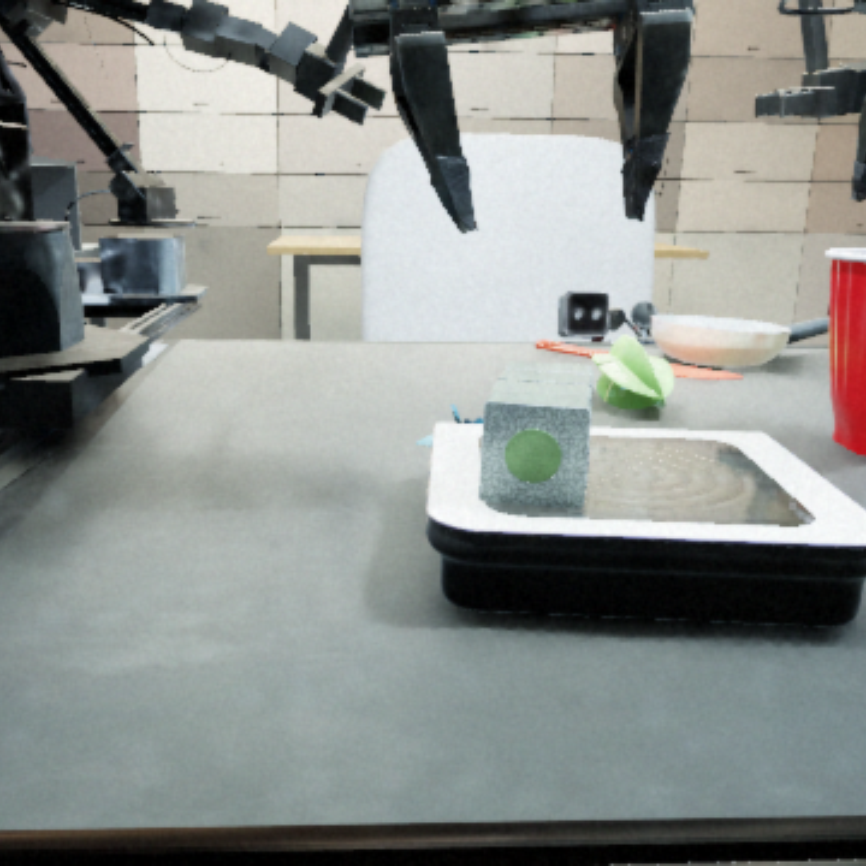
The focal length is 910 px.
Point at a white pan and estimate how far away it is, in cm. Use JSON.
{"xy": [701, 345], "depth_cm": 76.2}
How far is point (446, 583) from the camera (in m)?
0.316
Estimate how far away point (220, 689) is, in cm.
26.4
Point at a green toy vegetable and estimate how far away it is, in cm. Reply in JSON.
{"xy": [633, 381], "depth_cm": 60.3}
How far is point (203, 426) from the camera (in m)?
0.559
